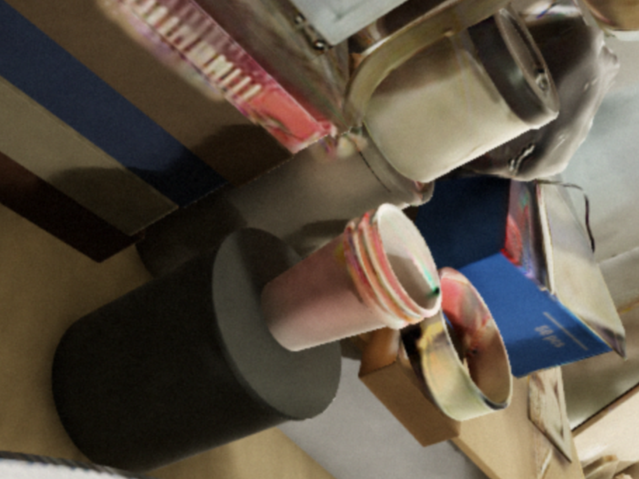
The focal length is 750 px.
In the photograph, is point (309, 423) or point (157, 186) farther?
point (309, 423)

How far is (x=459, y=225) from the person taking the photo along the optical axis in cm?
43.9

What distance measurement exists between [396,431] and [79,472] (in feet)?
1.31

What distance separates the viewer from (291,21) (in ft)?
0.98

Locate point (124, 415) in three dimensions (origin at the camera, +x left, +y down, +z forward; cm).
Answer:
(8.3, 7.5, 32.3)

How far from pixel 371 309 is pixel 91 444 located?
14.6 cm

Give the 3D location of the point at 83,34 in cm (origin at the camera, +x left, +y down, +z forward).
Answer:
(8.9, -7.8, 28.6)

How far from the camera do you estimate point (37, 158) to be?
1.102 ft

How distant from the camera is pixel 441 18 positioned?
0.976 feet

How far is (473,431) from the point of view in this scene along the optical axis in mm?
427

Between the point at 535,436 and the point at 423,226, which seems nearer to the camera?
the point at 423,226

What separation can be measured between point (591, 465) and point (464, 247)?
631 mm

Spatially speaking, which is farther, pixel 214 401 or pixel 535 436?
pixel 535 436

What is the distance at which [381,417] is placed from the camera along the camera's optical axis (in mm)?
449

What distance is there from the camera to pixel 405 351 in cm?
35.6

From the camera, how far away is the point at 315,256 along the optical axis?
0.31m
